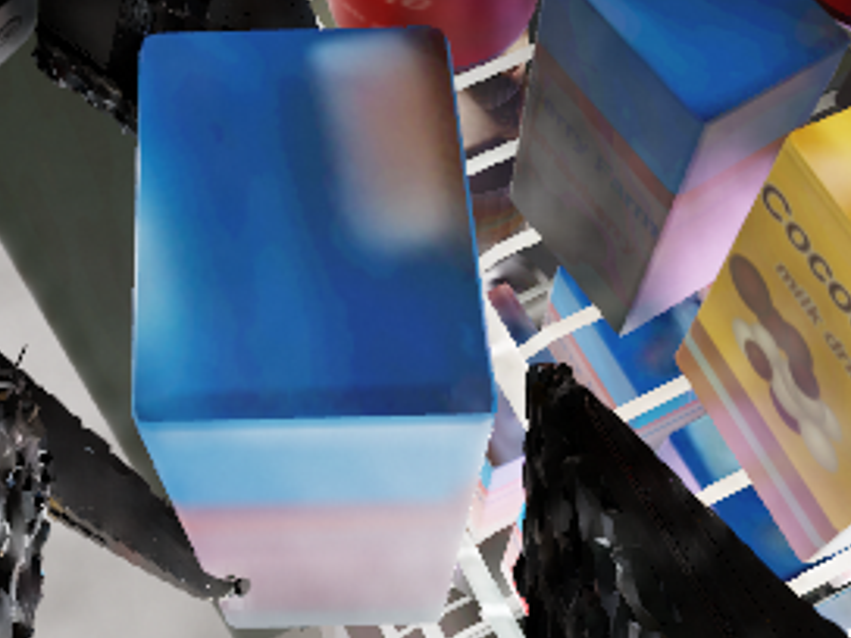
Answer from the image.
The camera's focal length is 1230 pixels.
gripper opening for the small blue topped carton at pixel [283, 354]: 2.9cm
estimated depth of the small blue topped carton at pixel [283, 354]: 9.8cm
